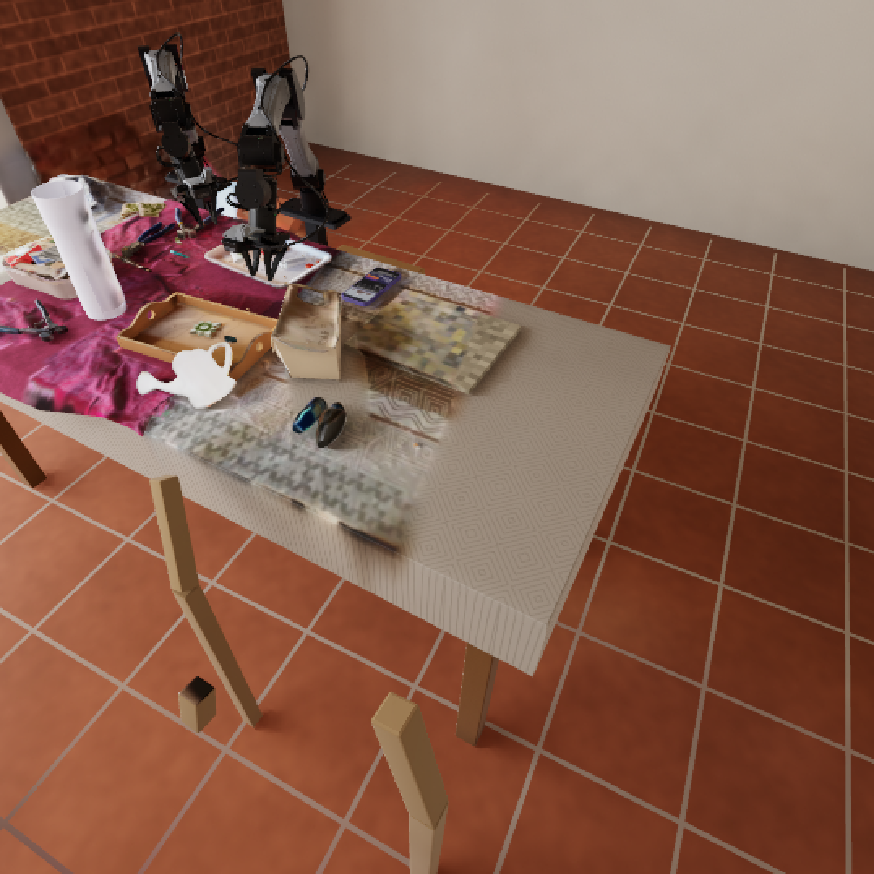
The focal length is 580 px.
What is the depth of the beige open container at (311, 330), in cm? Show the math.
True span ~ 13.0 cm
Edges: (274, 330), (340, 331)
Span in pixels = sqrt((340 - 274)**2 + (331 - 330)**2) = 66 px
Distance from the camera = focal length * true span / span in pixels = 580 * 13.0 / 66 = 114.2 cm
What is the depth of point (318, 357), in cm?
114.5
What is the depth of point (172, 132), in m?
1.289
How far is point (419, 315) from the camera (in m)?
1.327
